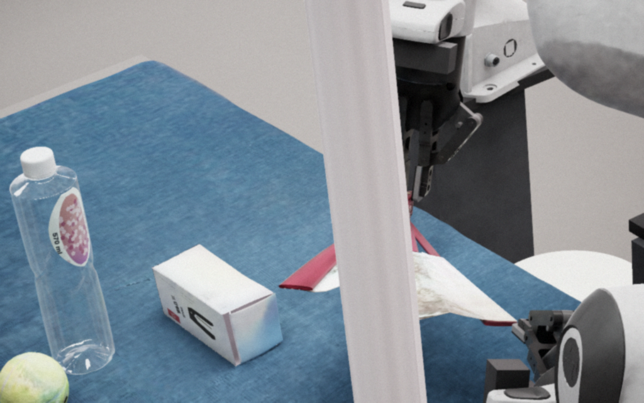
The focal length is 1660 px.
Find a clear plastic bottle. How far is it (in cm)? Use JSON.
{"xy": [89, 340], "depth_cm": 158.2}
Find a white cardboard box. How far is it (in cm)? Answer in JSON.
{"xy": [237, 318], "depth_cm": 156.3}
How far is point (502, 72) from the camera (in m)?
2.016
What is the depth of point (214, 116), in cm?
204.2
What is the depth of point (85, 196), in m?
1.905
